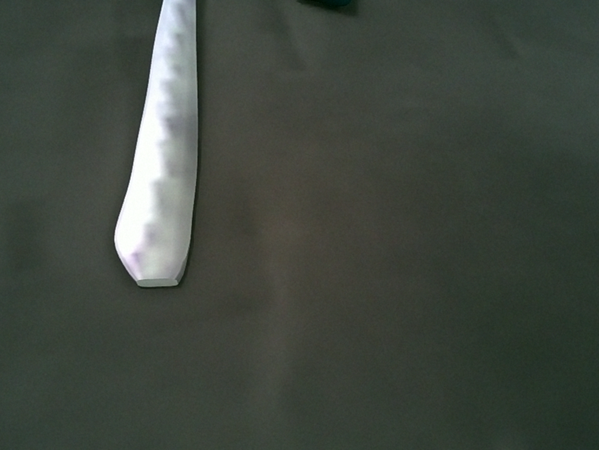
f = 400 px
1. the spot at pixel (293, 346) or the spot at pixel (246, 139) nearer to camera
the spot at pixel (293, 346)
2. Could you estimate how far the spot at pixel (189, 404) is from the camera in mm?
approximately 74 mm
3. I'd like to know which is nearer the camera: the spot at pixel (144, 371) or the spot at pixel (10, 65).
the spot at pixel (144, 371)
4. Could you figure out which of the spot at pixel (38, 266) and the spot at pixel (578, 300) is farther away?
the spot at pixel (578, 300)
